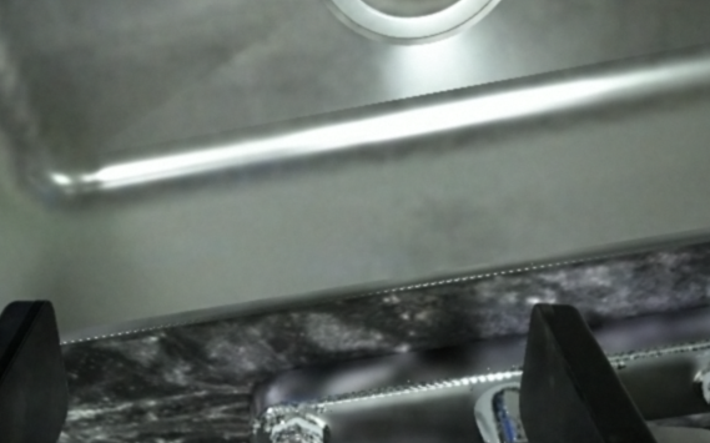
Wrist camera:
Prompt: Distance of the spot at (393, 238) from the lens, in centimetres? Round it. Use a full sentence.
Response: Seen from the camera, the spot at (393, 238) lies at a depth of 41 cm.

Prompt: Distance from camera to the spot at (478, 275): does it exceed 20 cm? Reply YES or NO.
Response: YES

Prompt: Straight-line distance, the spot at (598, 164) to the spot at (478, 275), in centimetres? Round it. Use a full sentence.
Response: The 3D distance between the spot at (598, 164) and the spot at (478, 275) comes to 11 cm.

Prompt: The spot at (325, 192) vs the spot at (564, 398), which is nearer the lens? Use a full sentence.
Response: In the depth comparison of the spot at (325, 192) and the spot at (564, 398), the closer one is the spot at (564, 398).

